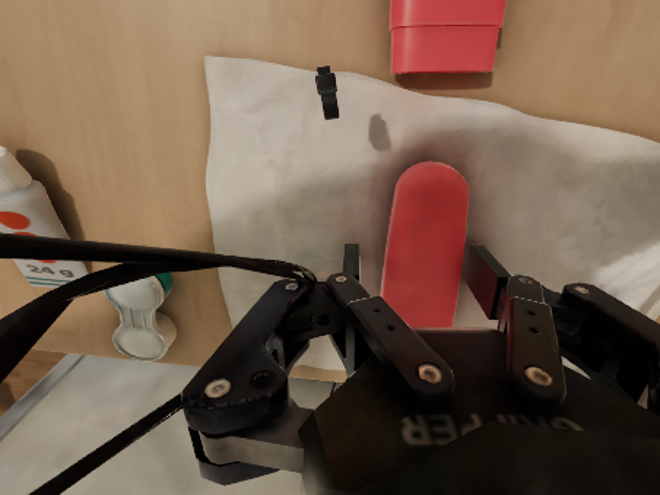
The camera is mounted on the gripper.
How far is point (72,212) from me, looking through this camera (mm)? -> 177
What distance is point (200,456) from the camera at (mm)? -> 81
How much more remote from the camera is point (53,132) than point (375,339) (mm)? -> 75
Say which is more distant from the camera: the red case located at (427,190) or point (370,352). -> red case located at (427,190)
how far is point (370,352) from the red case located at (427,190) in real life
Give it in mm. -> 74
